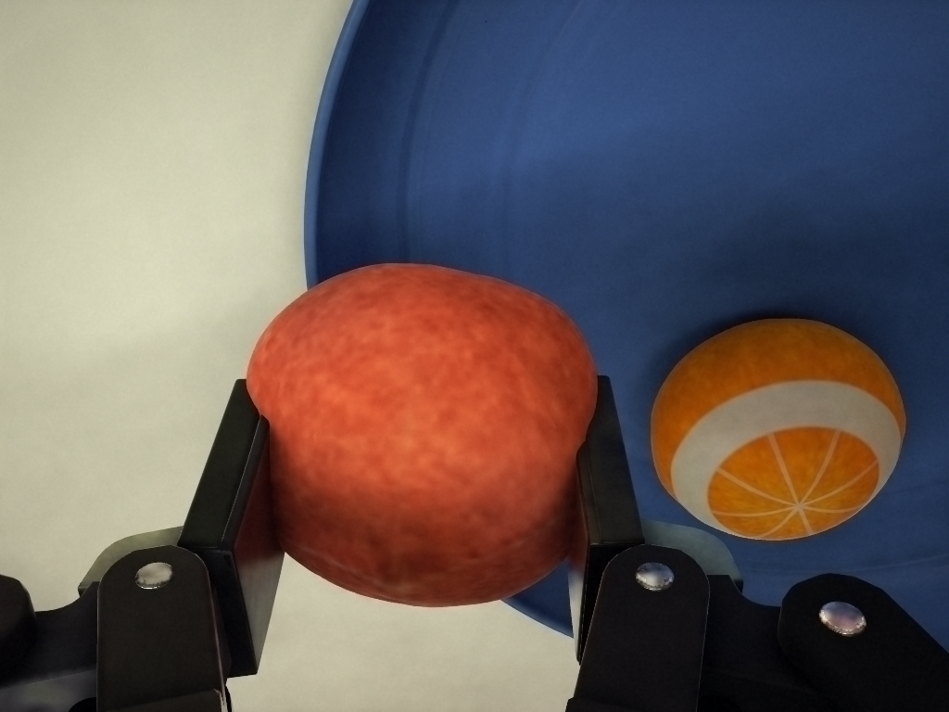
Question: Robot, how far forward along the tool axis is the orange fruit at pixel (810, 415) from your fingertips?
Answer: about 4.8 cm

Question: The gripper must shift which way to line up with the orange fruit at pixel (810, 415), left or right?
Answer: right

